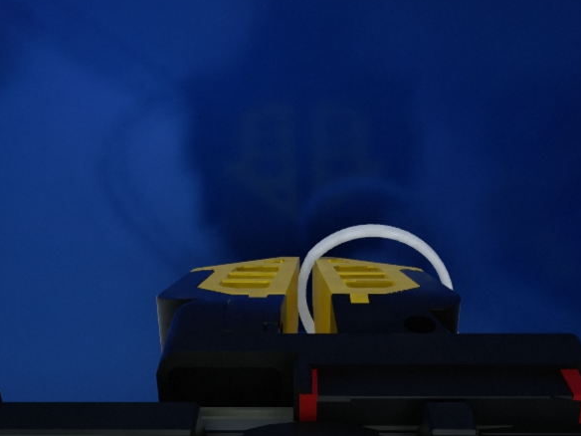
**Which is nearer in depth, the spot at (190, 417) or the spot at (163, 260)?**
the spot at (190, 417)

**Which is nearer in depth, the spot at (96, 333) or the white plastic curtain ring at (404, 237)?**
the white plastic curtain ring at (404, 237)

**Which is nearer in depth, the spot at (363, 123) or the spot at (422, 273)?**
the spot at (422, 273)

